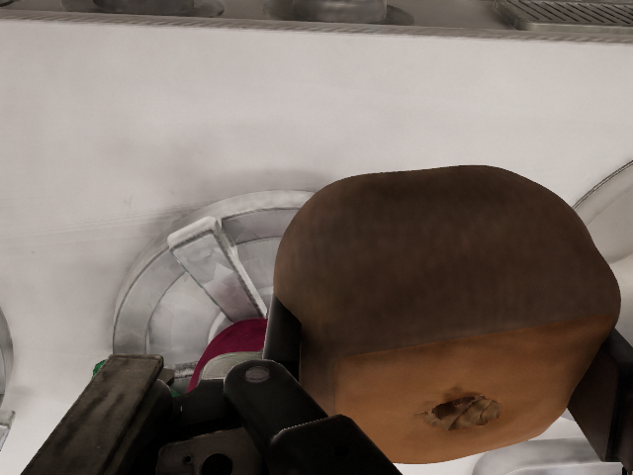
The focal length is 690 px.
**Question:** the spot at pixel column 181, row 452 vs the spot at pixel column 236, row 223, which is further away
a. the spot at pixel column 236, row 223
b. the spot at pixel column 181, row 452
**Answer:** a. the spot at pixel column 236, row 223

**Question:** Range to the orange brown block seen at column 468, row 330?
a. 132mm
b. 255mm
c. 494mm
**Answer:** a. 132mm

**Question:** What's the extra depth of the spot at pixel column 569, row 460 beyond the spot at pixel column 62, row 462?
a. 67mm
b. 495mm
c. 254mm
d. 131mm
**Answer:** c. 254mm

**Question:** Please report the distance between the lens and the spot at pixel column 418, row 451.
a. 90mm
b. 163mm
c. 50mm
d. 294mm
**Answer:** b. 163mm

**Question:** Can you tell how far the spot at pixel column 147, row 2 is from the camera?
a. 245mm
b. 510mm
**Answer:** a. 245mm

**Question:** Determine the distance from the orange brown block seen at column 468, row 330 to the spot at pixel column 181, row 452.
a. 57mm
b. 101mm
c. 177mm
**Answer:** a. 57mm

